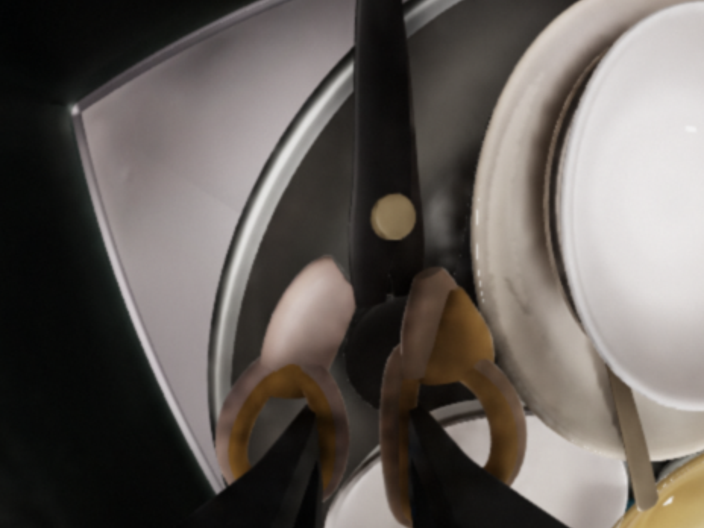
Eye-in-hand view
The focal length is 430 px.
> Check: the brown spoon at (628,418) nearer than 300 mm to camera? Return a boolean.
true
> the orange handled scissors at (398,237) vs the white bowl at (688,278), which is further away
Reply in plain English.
Seen from the camera, of the orange handled scissors at (398,237) and the white bowl at (688,278) the further one is the white bowl.
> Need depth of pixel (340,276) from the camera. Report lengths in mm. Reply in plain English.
The z-distance from the camera to pixel (340,276) is 88 mm.
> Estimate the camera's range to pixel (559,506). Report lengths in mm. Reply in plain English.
Pixel (559,506) sits 151 mm from the camera.
